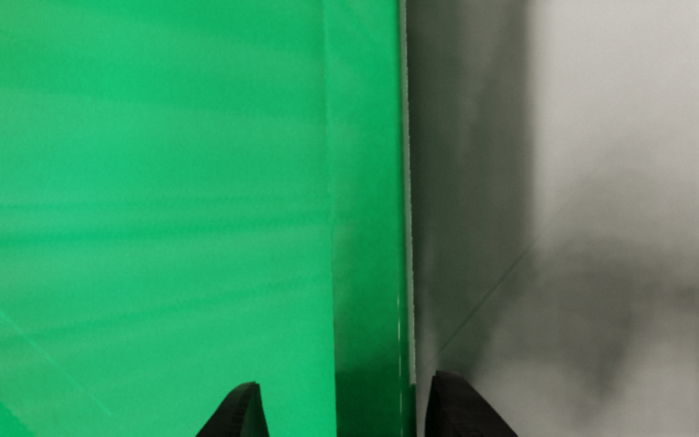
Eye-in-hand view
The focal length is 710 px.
Tell me the distance from the viewpoint to the surface at (301, 267). (in cm) Number only.
Answer: 14.9
depth of the surface at (264, 29)
(in cm) Number only.
Answer: 15.1
Which one is more distant from the lens: the surface at (533, 297) or the surface at (110, 104)?
Answer: surface at (110, 104)
i need the depth for the surface at (646, 141)
(in cm) Number only.
Answer: 11.2
What's the camera depth reading for the surface at (410, 358)? (in cm) Number only.
Answer: 10.1
How far away does the surface at (254, 376) sit from the point where this was shot? (in cm) Number only.
Answer: 15.8
